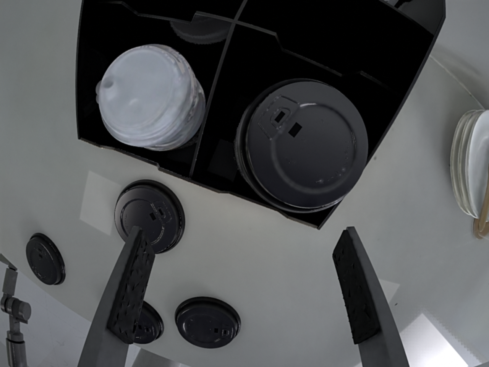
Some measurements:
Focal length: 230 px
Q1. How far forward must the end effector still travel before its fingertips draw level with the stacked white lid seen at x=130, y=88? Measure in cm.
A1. 10.4 cm

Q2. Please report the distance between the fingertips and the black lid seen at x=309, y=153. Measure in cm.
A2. 6.7 cm

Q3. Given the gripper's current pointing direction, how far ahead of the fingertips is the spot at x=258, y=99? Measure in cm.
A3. 7.3 cm

